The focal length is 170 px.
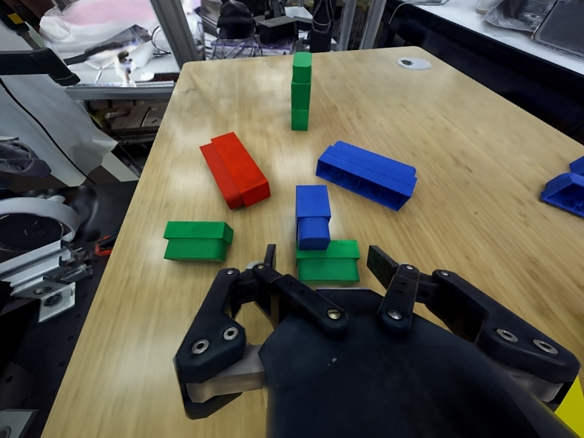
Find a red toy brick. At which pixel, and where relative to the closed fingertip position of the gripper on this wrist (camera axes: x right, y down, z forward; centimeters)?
(248,178), offset (-8.5, -8.4, 5.0)

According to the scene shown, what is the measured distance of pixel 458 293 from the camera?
9.3 cm

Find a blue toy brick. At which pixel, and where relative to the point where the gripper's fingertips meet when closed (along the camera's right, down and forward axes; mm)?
[309, 208], offset (-12, -40, -14)

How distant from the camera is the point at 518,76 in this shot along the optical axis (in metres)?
0.453

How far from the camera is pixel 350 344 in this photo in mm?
64

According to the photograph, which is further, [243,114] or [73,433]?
[243,114]

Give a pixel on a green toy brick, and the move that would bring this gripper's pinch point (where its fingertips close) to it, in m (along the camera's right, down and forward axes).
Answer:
(333, 260), offset (0.013, 0.011, -0.005)

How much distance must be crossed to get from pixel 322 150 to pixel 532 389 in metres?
0.299

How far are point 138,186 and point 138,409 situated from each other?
0.848 feet

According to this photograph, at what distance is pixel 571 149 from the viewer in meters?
0.297

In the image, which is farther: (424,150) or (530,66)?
(530,66)

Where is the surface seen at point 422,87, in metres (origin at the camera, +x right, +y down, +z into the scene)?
(0.322, -0.323, 0.418)

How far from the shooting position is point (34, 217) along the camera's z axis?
267 mm

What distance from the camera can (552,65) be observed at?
1.280 feet

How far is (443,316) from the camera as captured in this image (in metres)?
0.103

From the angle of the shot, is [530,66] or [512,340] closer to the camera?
[512,340]

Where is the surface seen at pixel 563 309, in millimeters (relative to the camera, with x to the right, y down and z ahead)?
(272, 91, 170)

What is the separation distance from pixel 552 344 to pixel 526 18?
0.883 meters

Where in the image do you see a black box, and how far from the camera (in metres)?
(274,39), 0.549 metres

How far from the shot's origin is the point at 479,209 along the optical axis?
0.233 metres

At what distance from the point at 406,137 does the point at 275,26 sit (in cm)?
56.3
